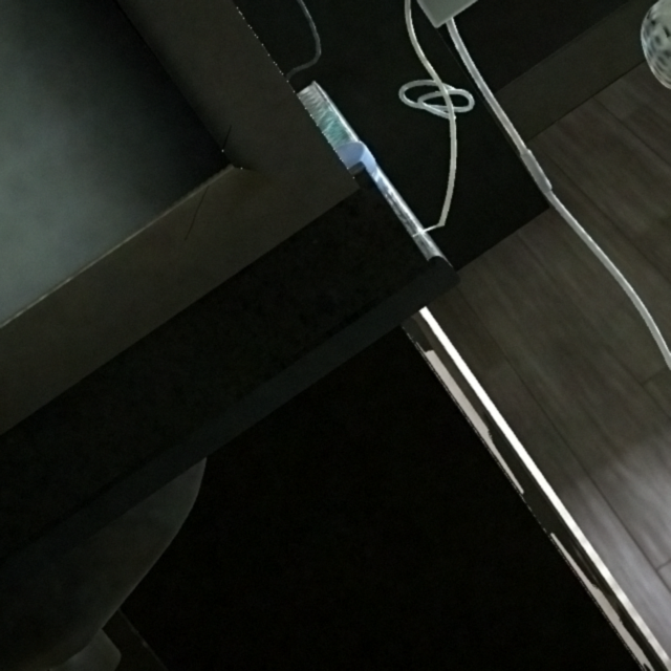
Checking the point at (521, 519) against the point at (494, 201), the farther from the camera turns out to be the point at (494, 201).
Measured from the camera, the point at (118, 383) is 6ft away.
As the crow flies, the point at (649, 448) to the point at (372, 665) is 3ft.
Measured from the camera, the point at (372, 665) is 8ft away.
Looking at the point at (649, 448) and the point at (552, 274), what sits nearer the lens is the point at (649, 448).
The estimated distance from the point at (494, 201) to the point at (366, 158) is 7ft.
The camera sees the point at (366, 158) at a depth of 7ft.
